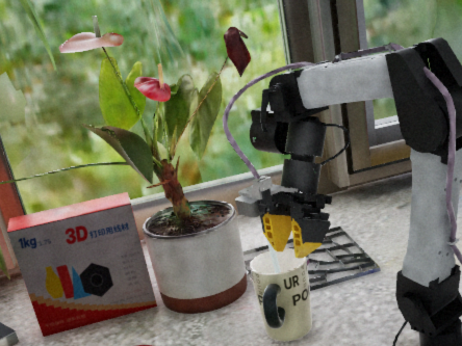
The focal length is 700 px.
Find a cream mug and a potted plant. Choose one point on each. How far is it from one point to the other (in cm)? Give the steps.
Cream mug: at (282, 316), depth ~ 109.4 cm
Potted plant: at (188, 278), depth ~ 122.6 cm
Offset in the image plane ~ 17.8 cm
Depth offset = 122.6 - 109.4 = 13.2 cm
Distance = sqrt(offset in the image plane**2 + depth offset**2) = sqrt(17.8**2 + 13.2**2) = 22.2 cm
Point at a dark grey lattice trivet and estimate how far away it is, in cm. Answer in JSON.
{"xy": [326, 284], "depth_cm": 128.8}
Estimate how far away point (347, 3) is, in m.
1.45
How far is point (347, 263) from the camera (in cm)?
136.1
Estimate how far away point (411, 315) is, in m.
0.97
